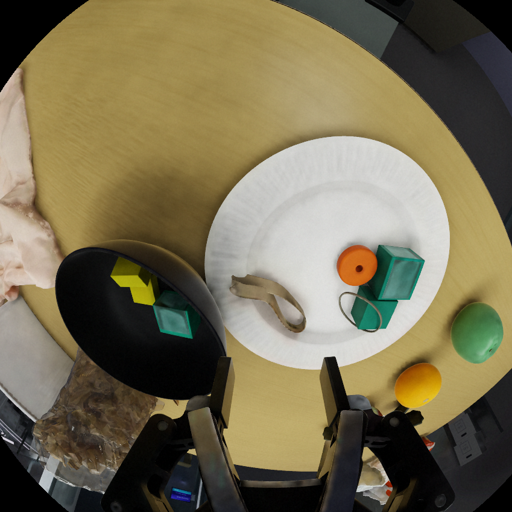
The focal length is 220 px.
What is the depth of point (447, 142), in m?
0.133
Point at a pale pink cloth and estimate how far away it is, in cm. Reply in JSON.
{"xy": [37, 249], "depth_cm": 15.2}
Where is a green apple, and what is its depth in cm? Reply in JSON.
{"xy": [482, 333], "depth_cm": 16.6}
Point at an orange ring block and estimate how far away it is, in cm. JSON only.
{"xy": [350, 268], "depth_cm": 17.5}
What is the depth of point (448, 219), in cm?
16.6
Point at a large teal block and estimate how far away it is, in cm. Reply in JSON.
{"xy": [401, 281], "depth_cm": 16.3}
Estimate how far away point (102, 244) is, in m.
0.117
